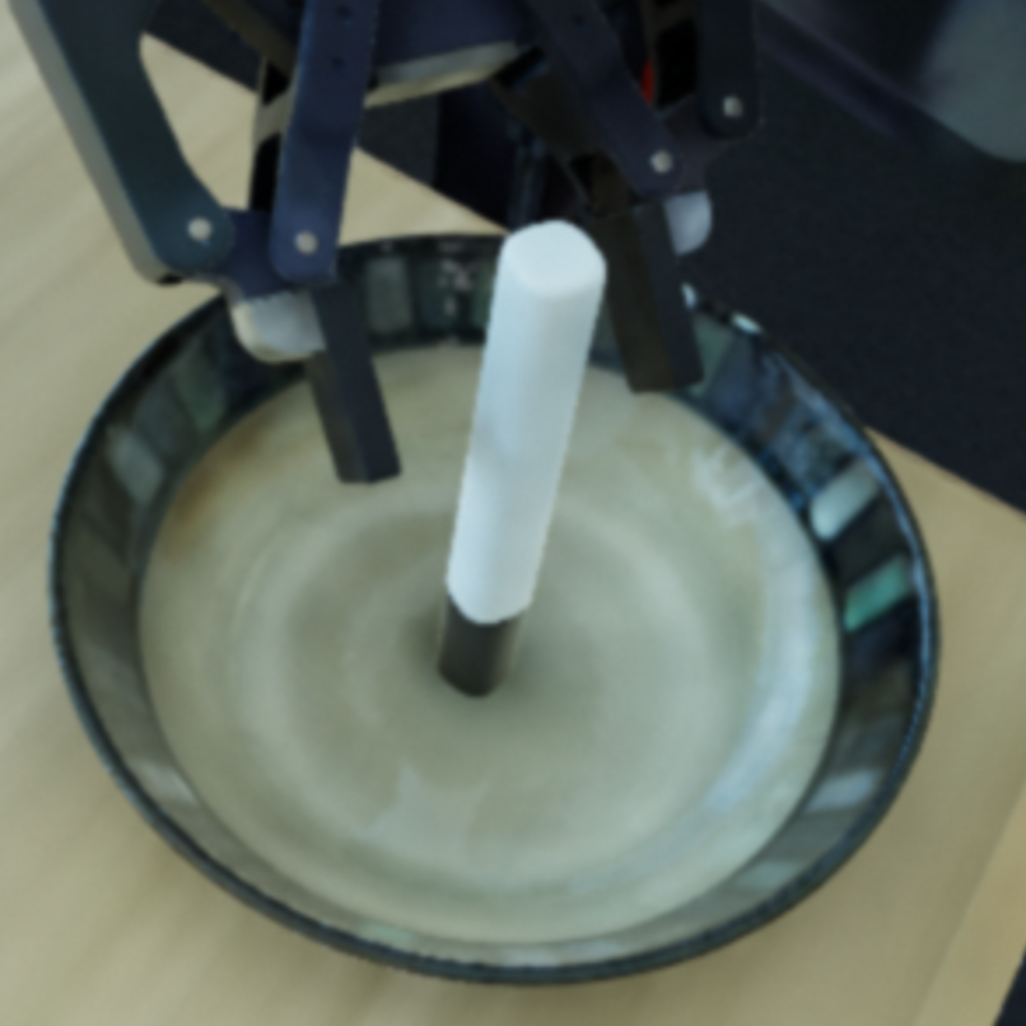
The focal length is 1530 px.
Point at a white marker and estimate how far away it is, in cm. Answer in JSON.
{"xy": [498, 569], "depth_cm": 33.3}
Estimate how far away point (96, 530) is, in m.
0.342
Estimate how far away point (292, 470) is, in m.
0.396
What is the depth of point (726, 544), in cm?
40.6
